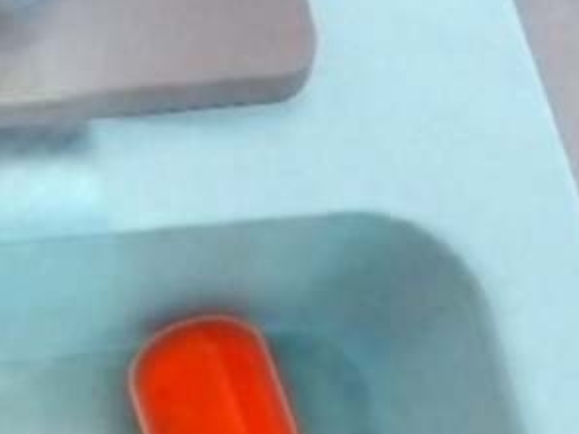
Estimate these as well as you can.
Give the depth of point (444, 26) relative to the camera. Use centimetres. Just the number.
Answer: 22.5
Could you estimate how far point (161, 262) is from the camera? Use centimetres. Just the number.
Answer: 21.1
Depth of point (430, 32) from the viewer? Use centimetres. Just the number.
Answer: 22.4
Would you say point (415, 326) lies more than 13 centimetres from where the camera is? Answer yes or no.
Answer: yes
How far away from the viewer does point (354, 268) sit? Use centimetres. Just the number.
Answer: 22.7
